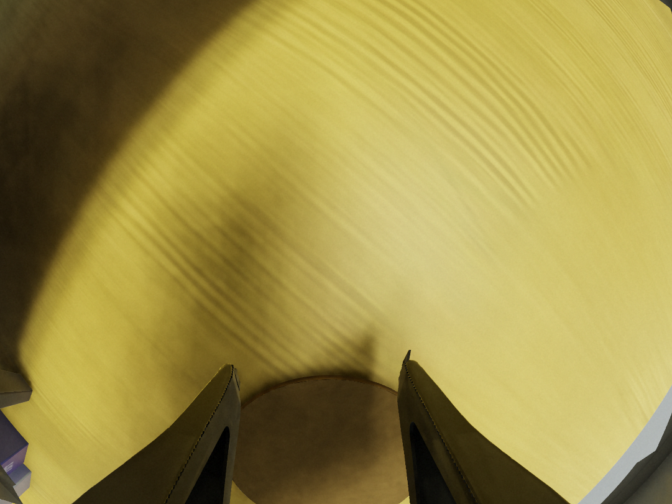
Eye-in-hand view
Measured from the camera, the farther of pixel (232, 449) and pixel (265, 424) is pixel (265, 424).
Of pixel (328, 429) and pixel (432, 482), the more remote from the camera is pixel (328, 429).
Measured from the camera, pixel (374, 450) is 13 centimeters away.
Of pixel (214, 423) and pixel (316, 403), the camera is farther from pixel (316, 403).
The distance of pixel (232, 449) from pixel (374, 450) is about 7 centimeters.
